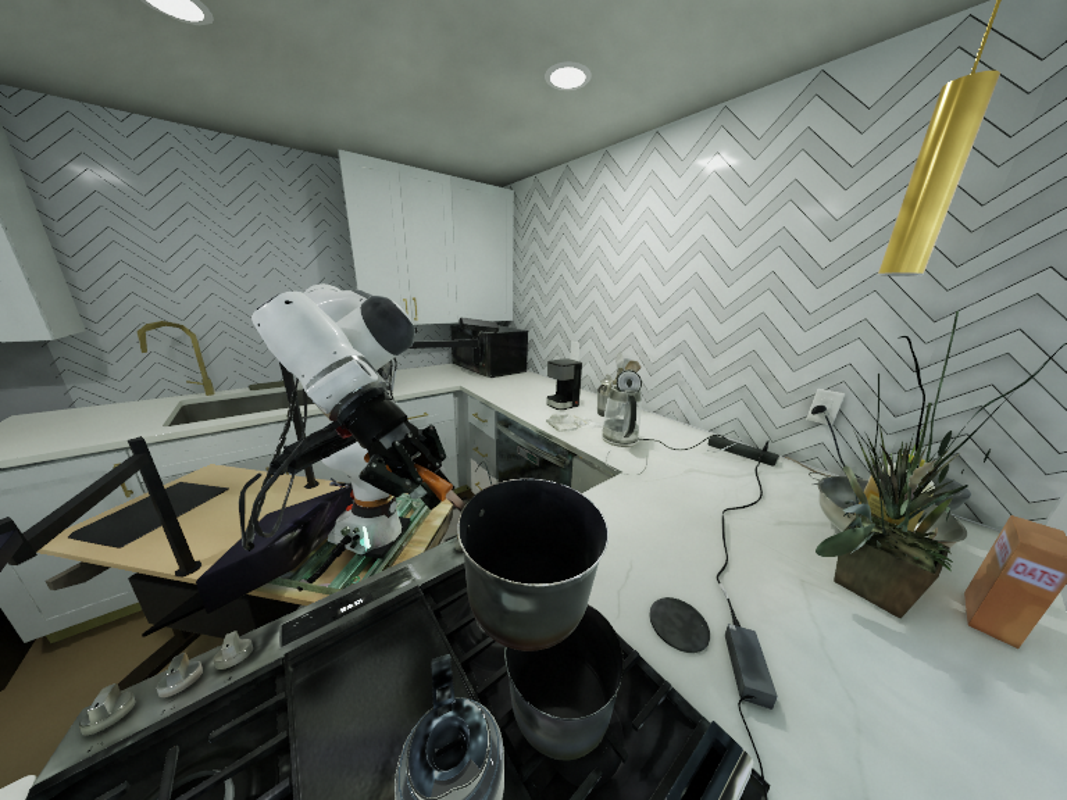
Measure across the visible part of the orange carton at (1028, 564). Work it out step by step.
Real size ≈ 24.0 cm
Endpoints: (987, 634), (1051, 527)
Size in pixels = √((1051 − 987)² + (634 − 527)²) = 125 px
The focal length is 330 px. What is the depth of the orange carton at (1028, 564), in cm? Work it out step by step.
Distance = focal length × real size ÷ size in pixels = 330 × 24.0 ÷ 125 = 63.4 cm
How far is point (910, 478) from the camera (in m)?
0.654
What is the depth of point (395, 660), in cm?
56.0
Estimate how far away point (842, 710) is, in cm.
53.0
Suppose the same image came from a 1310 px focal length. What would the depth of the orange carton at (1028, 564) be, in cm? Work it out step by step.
Distance = focal length × real size ÷ size in pixels = 1310 × 24.0 ÷ 125 = 251.5 cm
